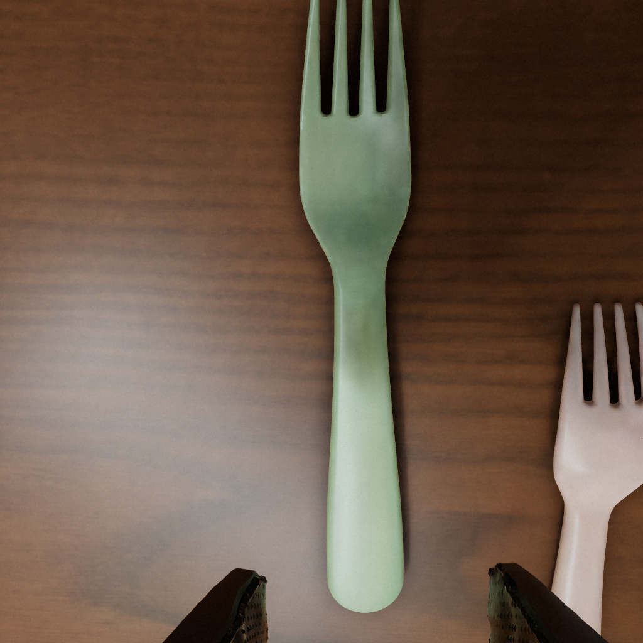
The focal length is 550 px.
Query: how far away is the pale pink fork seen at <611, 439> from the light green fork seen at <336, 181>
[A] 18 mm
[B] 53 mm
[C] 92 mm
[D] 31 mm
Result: C
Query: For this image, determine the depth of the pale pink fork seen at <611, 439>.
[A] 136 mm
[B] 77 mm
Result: A
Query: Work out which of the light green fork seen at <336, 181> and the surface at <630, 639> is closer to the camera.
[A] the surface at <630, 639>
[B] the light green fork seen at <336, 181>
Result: B
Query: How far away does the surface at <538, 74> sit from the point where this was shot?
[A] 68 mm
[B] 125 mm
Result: B
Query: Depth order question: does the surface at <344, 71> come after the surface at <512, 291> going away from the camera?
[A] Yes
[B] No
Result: B
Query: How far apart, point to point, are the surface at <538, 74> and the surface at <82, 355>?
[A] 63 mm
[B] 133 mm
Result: B
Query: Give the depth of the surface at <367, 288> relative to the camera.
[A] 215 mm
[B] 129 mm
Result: B
